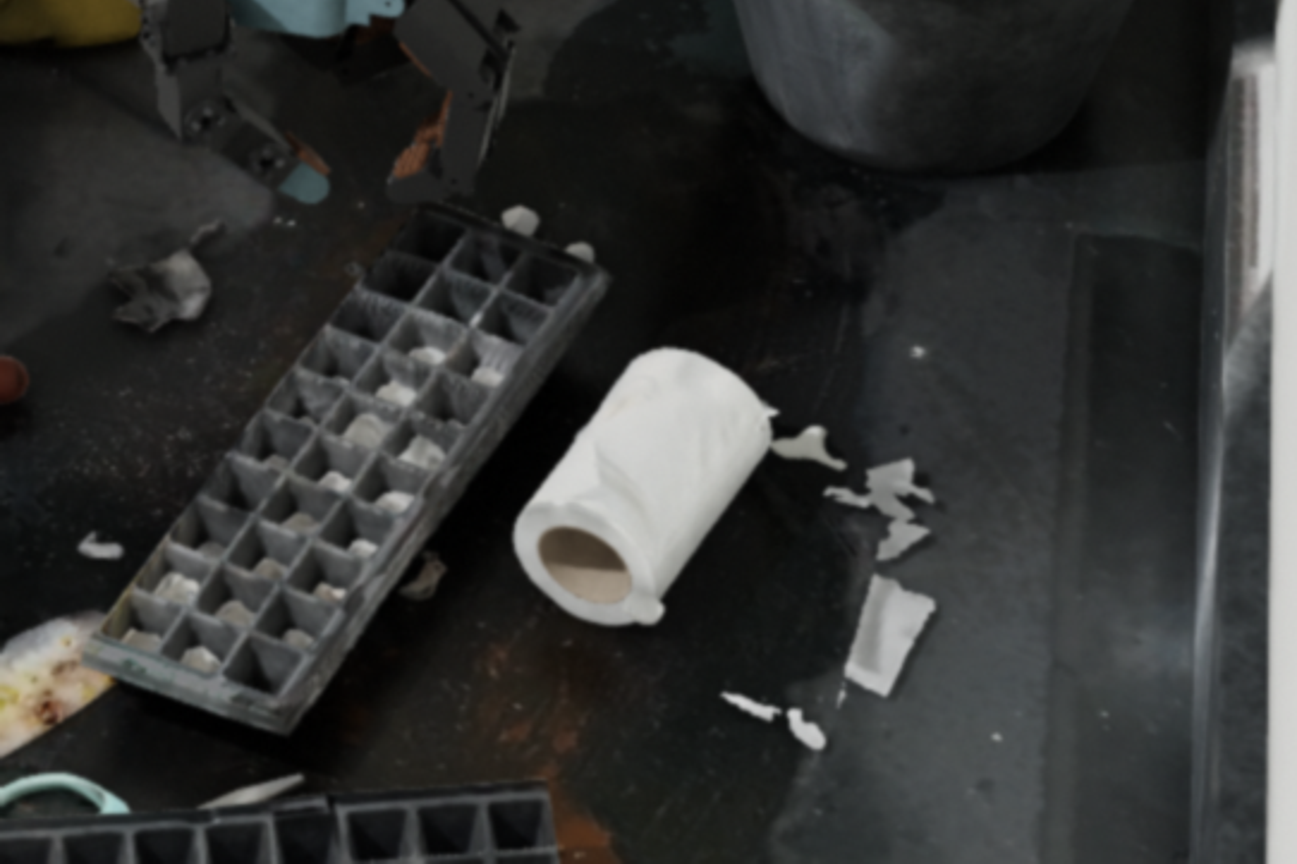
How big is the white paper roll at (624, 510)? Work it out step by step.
Actual span ≈ 11.8 cm
Endpoints: (563, 607), (718, 364)
Apparent span = √((718 − 563)² + (607 − 364)²) = 288 px
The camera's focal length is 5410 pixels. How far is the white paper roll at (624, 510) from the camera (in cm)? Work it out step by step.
Distance = focal length × actual span ÷ apparent span = 5410 × 11.8 ÷ 288 = 221.7 cm
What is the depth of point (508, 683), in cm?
215.0
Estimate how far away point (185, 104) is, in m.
2.135
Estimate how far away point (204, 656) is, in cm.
211.3
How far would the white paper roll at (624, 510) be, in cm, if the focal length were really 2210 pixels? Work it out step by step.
Distance = focal length × actual span ÷ apparent span = 2210 × 11.8 ÷ 288 = 90.5 cm
